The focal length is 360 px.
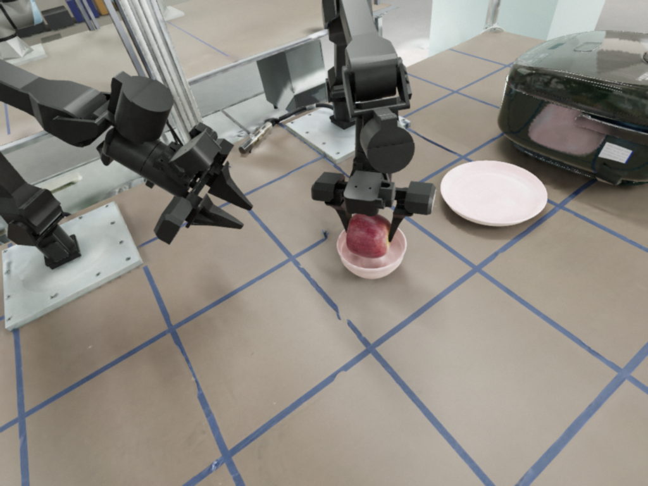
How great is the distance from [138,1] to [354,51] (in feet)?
1.77

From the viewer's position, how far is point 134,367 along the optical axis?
586 millimetres

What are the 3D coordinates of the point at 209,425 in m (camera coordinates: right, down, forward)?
(-0.160, 0.256, 0.510)

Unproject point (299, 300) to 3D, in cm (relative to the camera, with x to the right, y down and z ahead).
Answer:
(-4.3, 10.0, 63.8)

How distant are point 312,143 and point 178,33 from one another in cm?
140.3

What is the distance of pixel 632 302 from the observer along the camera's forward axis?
0.56 meters

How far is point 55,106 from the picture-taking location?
446mm

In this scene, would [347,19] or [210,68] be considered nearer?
[347,19]

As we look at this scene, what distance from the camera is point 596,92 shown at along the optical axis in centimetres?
63.2

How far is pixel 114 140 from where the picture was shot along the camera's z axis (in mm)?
476

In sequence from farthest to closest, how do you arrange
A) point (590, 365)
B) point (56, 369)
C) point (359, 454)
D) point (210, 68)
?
point (210, 68) → point (56, 369) → point (590, 365) → point (359, 454)

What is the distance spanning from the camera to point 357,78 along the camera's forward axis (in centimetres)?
45.5

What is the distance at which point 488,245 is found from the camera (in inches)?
26.39

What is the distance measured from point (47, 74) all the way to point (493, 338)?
2.08 metres

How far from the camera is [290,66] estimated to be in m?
2.13

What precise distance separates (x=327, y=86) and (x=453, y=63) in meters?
0.57

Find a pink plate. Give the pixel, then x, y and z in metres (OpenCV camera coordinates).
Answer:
(516, 186), at (0.401, -0.117, 0.759)

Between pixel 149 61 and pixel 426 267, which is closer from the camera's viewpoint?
pixel 426 267
